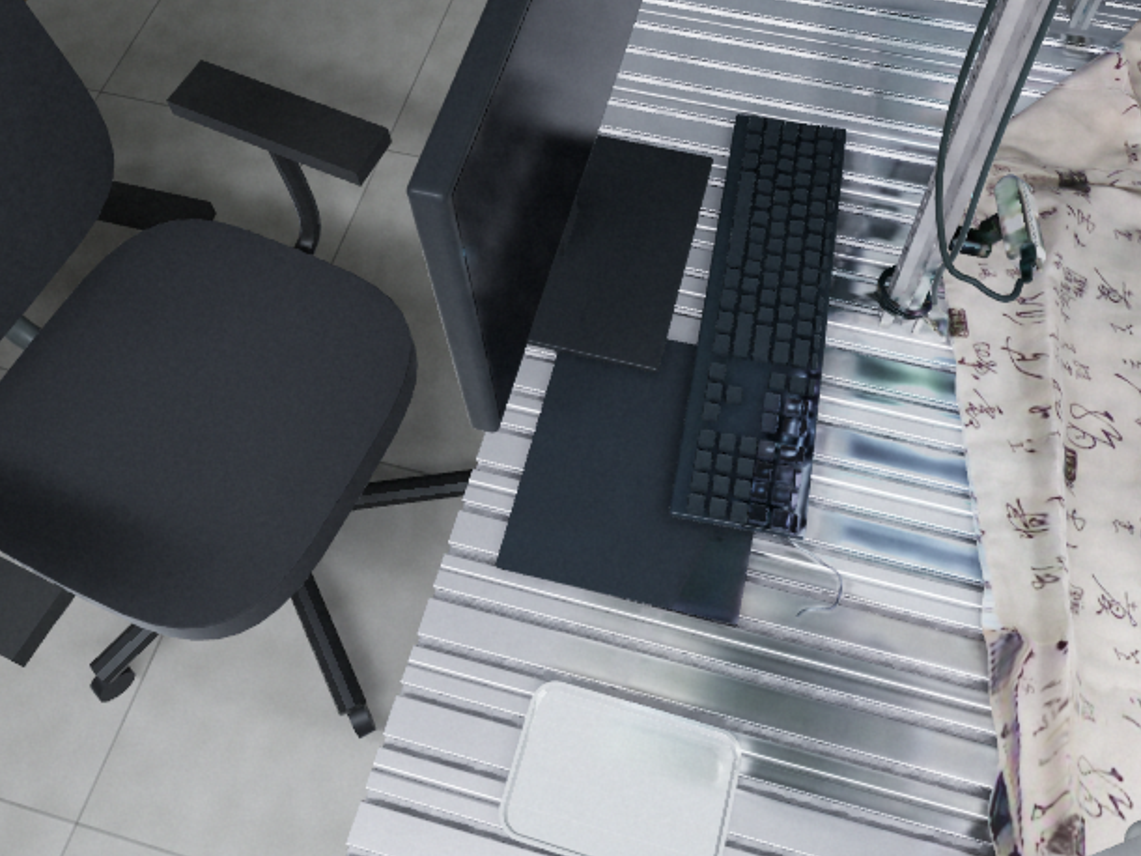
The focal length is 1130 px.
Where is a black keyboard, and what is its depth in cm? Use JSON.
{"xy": [742, 485], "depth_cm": 98.3}
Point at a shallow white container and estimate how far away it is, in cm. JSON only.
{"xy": [678, 776], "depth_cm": 87.9}
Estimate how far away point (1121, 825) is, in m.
0.852
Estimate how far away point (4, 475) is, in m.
1.311
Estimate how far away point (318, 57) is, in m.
2.290
